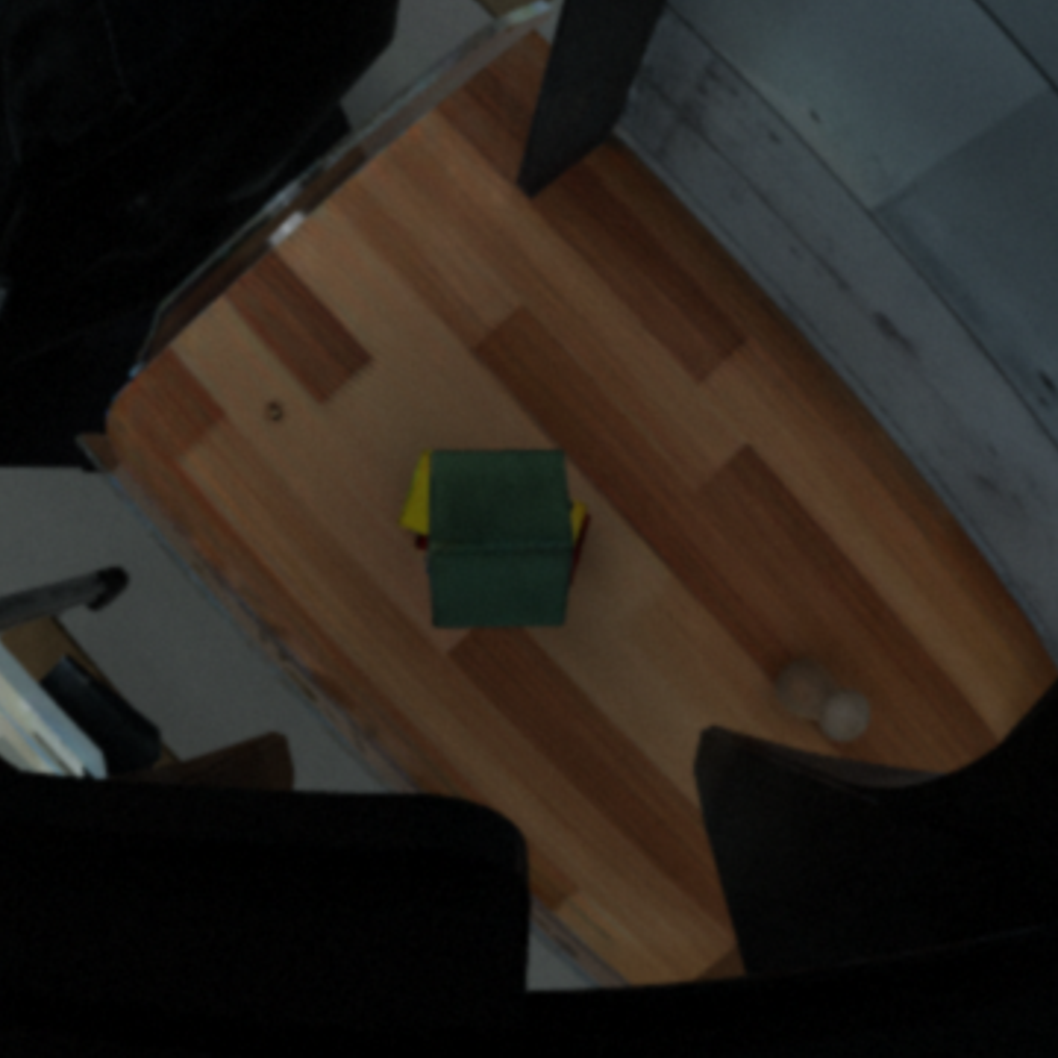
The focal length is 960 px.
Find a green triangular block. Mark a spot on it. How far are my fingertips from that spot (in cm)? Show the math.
Where the fingertips would meet: pixel (494, 753), depth ≈ 15.8 cm
Green triangular block: pixel (527, 521), depth ≈ 19.9 cm
Ahead = object depth - fingertip depth = 19.9 - 15.8 = 4.1 cm
Right of the fingertips ≈ 0.6 cm
Down from the fingertips ≈ -3.6 cm
Distance = √(ahead² + right² + down²) = √(4.1² + 0.6² + (-3.6)²) = 5.5 cm
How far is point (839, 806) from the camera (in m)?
0.10
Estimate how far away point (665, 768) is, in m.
0.39
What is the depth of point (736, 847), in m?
0.13
